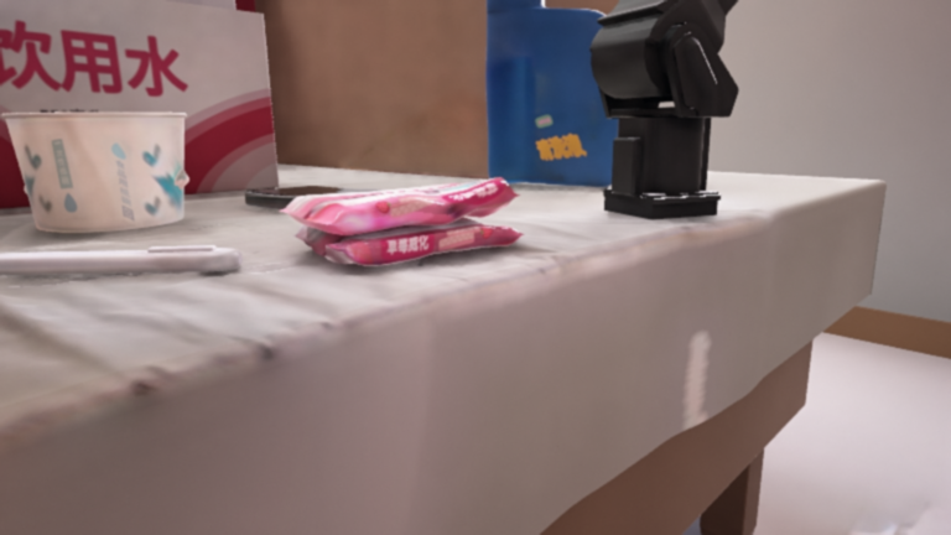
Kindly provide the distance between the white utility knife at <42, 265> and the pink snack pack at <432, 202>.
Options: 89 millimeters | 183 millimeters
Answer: 183 millimeters
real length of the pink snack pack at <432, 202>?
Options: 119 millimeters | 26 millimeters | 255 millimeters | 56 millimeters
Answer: 119 millimeters
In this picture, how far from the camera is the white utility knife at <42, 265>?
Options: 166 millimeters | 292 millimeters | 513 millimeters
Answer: 292 millimeters
